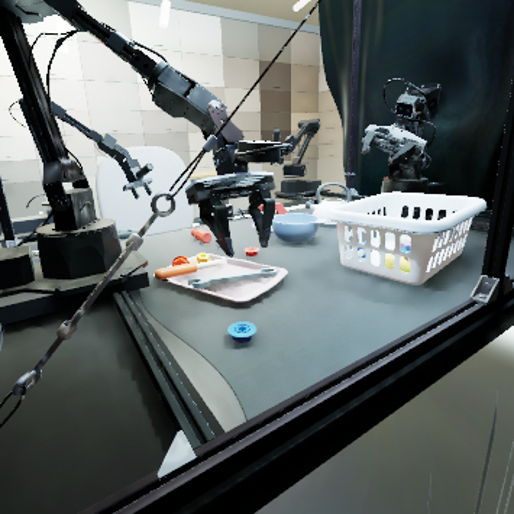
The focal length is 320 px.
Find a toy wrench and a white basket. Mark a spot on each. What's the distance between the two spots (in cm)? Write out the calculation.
Toy wrench: pixel (200, 284), depth ≈ 52.6 cm
White basket: pixel (427, 246), depth ≈ 49.6 cm
Gap across the image ≈ 36.0 cm
Depth gap = 52.6 − 49.6 = 3.0 cm
Straight-line distance = √(gap across the image² + depth gap²) = √(36.0² + 3.0²) = 36.1 cm
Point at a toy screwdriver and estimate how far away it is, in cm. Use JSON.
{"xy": [193, 268], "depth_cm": 60.3}
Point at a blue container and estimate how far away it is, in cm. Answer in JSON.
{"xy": [307, 228], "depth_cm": 76.0}
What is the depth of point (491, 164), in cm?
92.6
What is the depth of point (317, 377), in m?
0.333
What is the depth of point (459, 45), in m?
0.961
